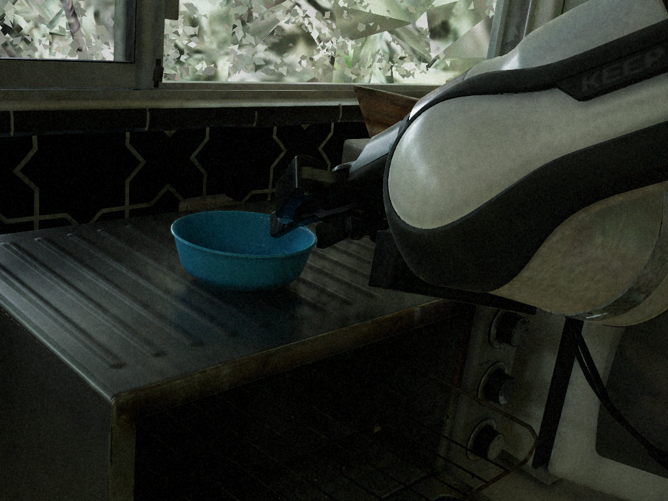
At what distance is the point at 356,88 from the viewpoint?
3.217ft

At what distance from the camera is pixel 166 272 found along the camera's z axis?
0.61m

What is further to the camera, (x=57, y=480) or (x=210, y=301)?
(x=210, y=301)

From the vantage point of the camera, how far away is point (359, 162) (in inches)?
20.91

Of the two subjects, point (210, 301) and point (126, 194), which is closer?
point (210, 301)

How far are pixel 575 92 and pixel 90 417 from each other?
0.33 m

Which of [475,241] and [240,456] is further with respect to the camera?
[240,456]

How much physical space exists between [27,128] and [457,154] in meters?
0.59

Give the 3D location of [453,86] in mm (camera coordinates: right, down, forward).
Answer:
(55, -76, 350)

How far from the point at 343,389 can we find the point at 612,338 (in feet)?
0.90

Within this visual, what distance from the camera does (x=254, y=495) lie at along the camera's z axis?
2.140ft

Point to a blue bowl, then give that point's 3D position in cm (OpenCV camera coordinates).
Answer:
[234, 262], at (-7.4, 0.9, 55.8)

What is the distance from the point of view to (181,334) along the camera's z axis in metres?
0.51

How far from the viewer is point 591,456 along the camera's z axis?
786 mm

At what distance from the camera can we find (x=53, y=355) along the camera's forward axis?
0.47m

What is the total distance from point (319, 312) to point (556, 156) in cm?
30.5

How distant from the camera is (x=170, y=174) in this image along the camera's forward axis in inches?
36.24

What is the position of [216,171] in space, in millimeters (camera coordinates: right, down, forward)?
(-150, -102, 967)
